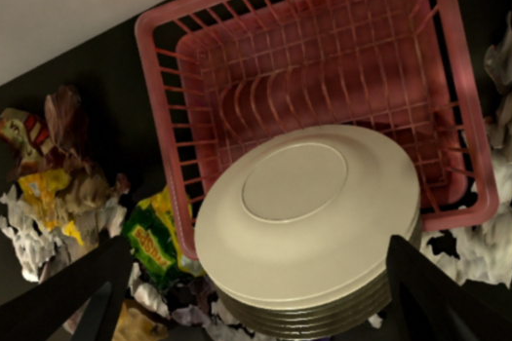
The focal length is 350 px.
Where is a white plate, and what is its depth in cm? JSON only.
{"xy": [308, 229], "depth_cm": 30.9}
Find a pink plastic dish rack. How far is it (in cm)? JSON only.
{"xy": [466, 100], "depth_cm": 32.9}
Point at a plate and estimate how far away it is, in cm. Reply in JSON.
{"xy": [274, 335], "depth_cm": 30.7}
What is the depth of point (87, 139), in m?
0.581
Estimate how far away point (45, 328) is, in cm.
7.9
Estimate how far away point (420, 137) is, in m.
0.450
